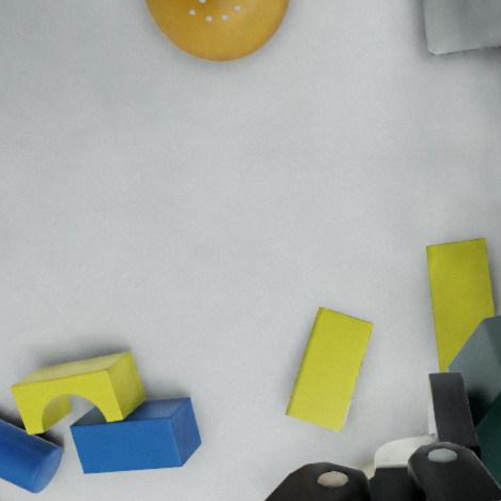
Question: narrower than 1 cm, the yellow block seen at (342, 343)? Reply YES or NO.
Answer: NO

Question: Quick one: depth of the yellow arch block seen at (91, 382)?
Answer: Close to 40.2 cm.

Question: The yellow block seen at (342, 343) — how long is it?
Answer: It measures roughly 6.0 cm.

